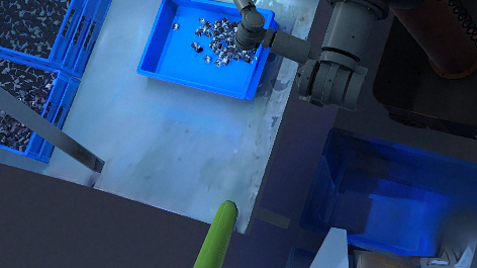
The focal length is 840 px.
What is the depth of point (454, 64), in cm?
274.3
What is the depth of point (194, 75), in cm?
276.0
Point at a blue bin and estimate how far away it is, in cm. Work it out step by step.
Position in the image: (453, 221)
Edge pixels: (385, 255), (418, 148)
Span in pixels = √((418 − 385)² + (255 − 148)²) = 112 px
Physical span ≈ 34.6 cm
Depth = focal length × physical span ÷ span in pixels = 840 × 34.6 ÷ 112 = 259.5 cm
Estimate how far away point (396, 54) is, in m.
2.956
